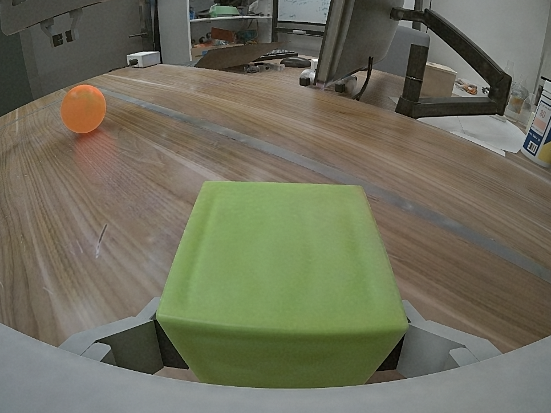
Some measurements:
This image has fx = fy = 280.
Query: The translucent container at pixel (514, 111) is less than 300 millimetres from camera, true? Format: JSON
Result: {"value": false}
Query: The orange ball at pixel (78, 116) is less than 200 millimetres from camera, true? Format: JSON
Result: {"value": false}
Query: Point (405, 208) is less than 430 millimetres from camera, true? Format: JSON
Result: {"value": true}
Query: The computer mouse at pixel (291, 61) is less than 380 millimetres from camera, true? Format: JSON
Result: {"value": false}
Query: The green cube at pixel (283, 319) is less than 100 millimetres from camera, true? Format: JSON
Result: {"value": true}
